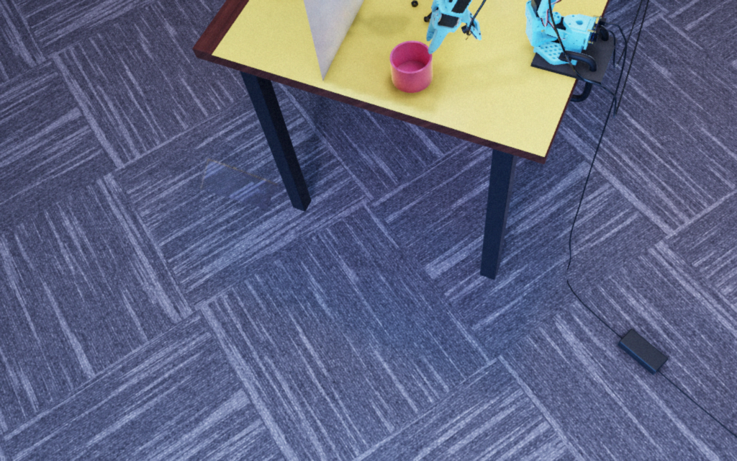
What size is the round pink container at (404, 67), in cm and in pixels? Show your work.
Actual span: about 9.8 cm
Edges: (410, 41), (410, 92)
Apparent span = 92 - 41 = 51 px
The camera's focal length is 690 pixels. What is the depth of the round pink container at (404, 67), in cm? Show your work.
Depth = focal length * actual span / apparent span = 690 * 9.8 / 51 = 132.6 cm
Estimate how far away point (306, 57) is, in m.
1.413
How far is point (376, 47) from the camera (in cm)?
140.6
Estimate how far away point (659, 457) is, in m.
1.683
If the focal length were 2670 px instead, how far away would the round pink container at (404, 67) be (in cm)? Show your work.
Depth = focal length * actual span / apparent span = 2670 * 9.8 / 51 = 513.1 cm
